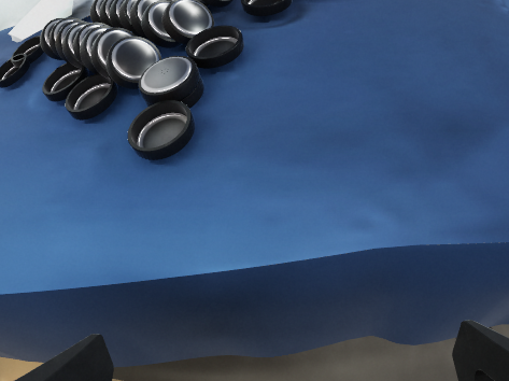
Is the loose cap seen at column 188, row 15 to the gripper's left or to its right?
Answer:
For the loose cap seen at column 188, row 15, it's left.
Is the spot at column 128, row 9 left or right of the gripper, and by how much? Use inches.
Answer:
Roughly 6.2 in left for the spot at column 128, row 9.
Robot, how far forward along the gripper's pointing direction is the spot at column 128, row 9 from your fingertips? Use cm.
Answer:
About 37.0 cm along the axis.
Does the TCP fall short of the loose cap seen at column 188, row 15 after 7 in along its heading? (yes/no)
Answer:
Yes
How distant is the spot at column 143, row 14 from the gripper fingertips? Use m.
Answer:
Estimated at 0.392 m.
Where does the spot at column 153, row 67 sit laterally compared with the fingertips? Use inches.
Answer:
For the spot at column 153, row 67: 4.3 in left.
